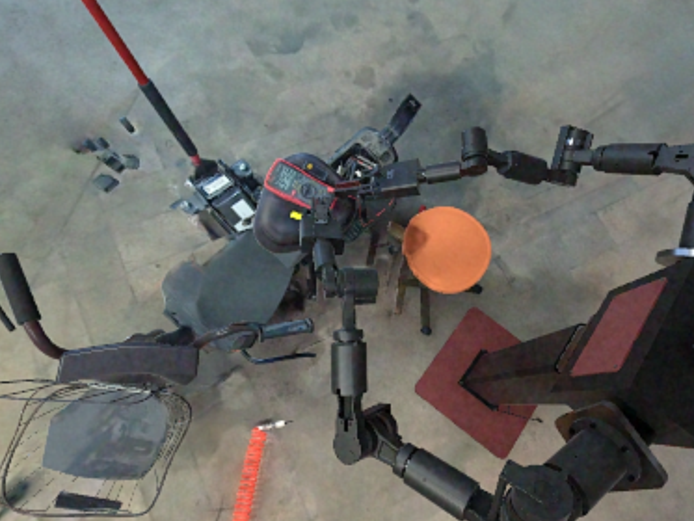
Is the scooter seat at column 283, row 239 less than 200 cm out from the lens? Yes.
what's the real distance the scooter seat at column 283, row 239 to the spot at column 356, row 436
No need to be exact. About 57 cm.
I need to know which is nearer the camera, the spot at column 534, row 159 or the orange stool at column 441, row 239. The spot at column 534, row 159.
